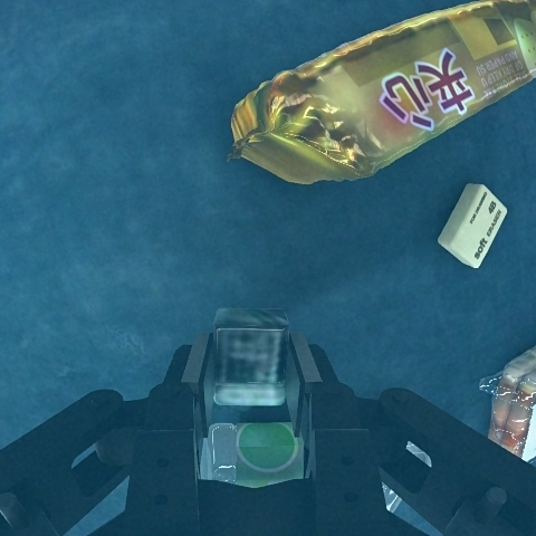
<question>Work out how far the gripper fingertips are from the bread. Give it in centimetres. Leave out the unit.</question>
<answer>19.3</answer>
